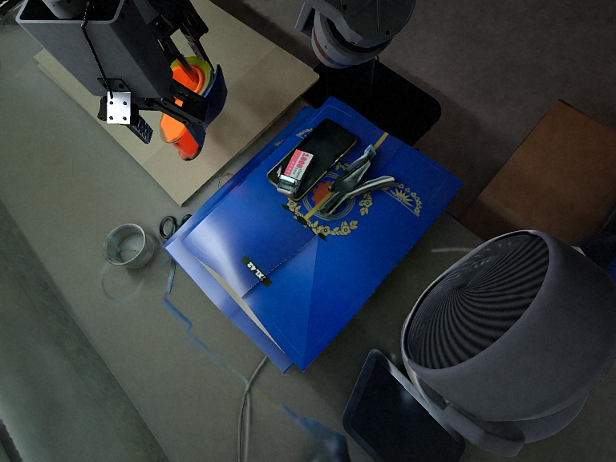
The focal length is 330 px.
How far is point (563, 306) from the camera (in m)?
0.254
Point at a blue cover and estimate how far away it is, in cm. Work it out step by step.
Location: (245, 245)
Edge pixels: (241, 307), (396, 138)
Size in pixels = √((396 - 241)² + (307 - 138)²) = 229 px
Actual size ≈ 38.8 cm
Distance from the camera = focal length × actual size / size in pixels = 330 × 38.8 / 229 = 55.9 cm
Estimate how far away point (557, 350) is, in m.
0.250
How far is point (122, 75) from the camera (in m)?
0.341
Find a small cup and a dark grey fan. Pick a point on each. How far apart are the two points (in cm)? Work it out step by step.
Small cup: at (117, 247), depth ≈ 62.0 cm
Dark grey fan: at (497, 346), depth ≈ 25.7 cm
Difference in the image plane ≈ 50.8 cm
Depth difference = 62.0 - 25.7 = 36.3 cm
Straight-line distance = √(difference in the image plane² + depth difference²) = √(50.8² + 36.3²) = 62.4 cm
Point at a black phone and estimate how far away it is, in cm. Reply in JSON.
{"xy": [330, 147], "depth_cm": 57.4}
